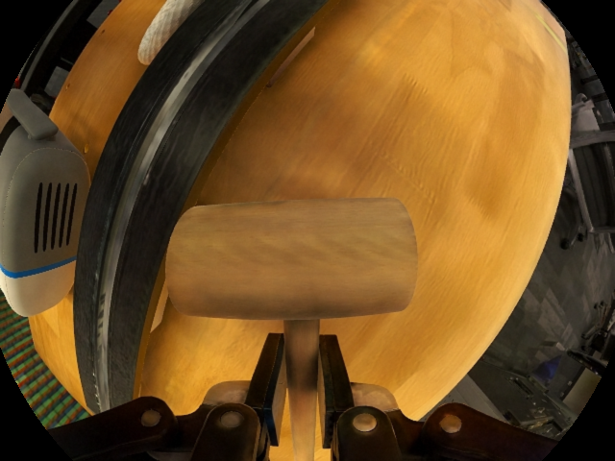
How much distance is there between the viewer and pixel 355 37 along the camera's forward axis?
4.96 inches

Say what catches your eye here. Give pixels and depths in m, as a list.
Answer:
- wooden mallet (235, 259): 0.049 m

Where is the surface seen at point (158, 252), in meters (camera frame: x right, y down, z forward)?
(-0.068, 0.010, 0.088)

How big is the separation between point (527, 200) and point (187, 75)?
27.5 centimetres

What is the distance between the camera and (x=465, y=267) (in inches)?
5.78

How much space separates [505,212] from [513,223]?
1.6 centimetres

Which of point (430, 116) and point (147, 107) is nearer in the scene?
point (147, 107)

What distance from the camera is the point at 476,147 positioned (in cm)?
13.5

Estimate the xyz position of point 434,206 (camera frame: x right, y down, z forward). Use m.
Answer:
(0.089, -0.017, 0.141)

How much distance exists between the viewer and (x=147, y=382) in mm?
165

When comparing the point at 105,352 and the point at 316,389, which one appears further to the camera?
the point at 105,352

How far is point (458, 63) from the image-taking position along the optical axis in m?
0.126

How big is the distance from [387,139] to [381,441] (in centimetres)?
15.3

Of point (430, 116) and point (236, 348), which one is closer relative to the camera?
point (430, 116)

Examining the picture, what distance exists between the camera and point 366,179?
0.140 meters

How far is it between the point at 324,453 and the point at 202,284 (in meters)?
0.288

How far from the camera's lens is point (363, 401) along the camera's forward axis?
1.79 inches

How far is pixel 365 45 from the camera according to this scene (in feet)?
0.416
